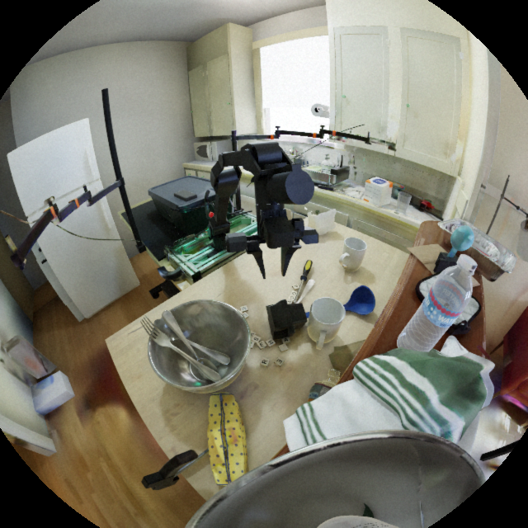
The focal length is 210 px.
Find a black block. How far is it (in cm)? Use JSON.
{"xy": [288, 313], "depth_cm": 51.1}
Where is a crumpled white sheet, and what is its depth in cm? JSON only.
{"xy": [328, 223], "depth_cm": 88.3}
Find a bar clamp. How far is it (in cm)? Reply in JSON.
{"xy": [178, 466], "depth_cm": 20.1}
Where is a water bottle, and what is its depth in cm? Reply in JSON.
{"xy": [425, 337], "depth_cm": 24.2}
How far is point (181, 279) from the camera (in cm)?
80.2
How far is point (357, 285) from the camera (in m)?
0.659
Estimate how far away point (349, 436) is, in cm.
11.5
